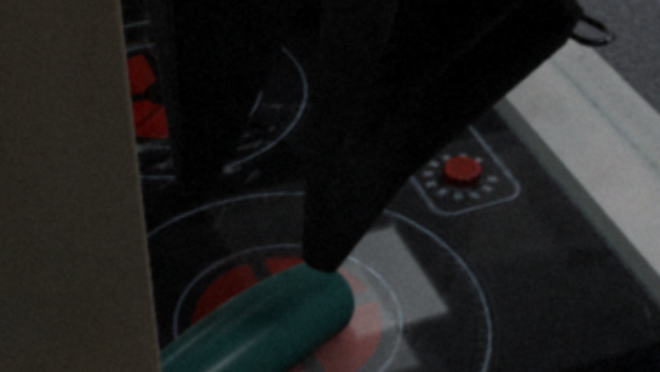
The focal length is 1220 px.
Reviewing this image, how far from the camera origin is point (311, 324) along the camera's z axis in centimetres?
30.2

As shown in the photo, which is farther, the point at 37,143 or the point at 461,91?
the point at 461,91

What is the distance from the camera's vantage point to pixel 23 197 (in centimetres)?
14.7

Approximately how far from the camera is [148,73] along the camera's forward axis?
41.6cm

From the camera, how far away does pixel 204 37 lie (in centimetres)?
27.9

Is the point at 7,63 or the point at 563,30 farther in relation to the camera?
the point at 563,30

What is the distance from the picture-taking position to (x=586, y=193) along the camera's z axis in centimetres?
37.0

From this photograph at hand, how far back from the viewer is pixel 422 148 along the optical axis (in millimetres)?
276

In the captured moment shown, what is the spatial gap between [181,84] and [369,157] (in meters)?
0.047

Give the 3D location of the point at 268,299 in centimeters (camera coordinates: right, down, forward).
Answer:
(-1.5, 2.8, 30.0)

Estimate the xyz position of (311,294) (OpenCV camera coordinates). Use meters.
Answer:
(-0.005, 0.027, 0.305)

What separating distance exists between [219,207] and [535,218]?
0.305 ft

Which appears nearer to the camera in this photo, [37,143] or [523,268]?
[37,143]

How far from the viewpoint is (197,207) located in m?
0.363

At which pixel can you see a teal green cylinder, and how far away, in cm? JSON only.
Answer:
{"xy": [242, 348], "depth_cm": 28.8}

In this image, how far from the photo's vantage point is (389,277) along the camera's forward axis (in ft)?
1.118

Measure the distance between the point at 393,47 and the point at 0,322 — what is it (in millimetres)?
118
